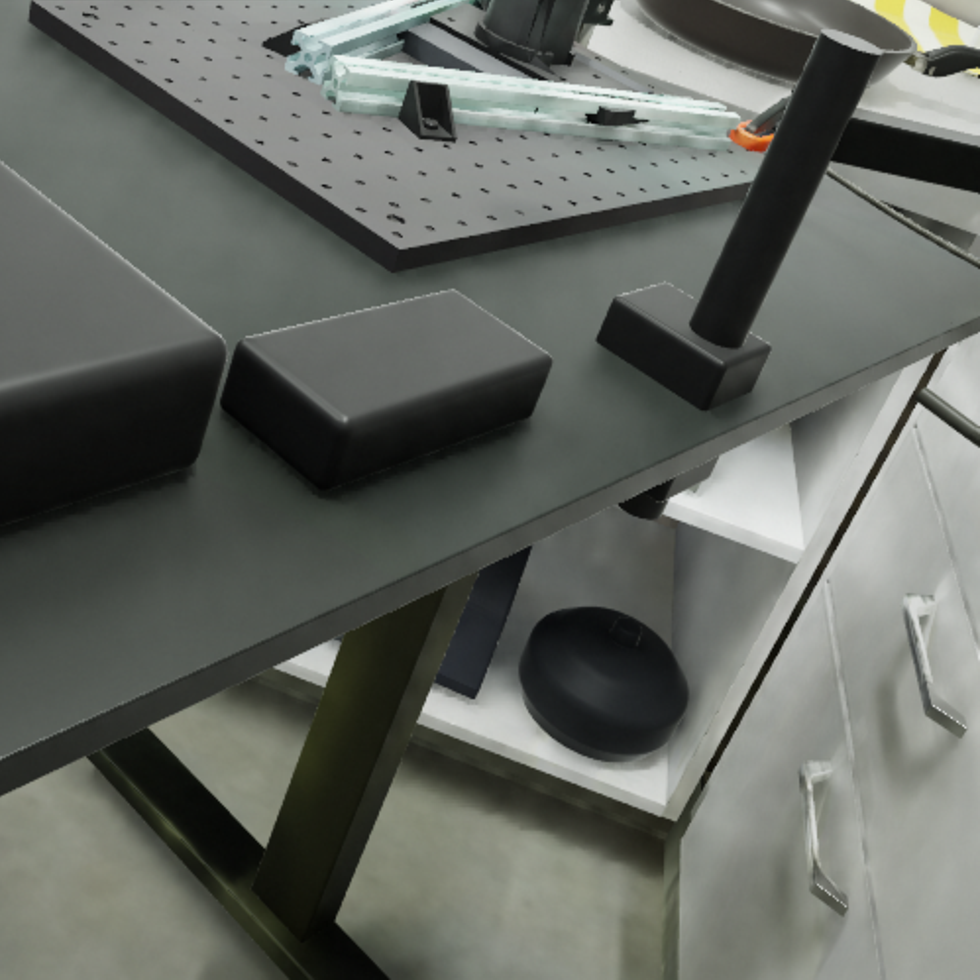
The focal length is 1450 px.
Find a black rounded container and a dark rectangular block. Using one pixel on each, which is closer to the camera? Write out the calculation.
Black rounded container: at (582, 658), depth ≈ 169.3 cm
Dark rectangular block: at (374, 403), depth ≈ 51.6 cm
Compare the depths: 51.6 < 169.3
Answer: dark rectangular block
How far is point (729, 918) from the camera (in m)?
1.40
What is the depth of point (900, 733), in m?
1.16
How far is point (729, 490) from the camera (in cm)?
156.9
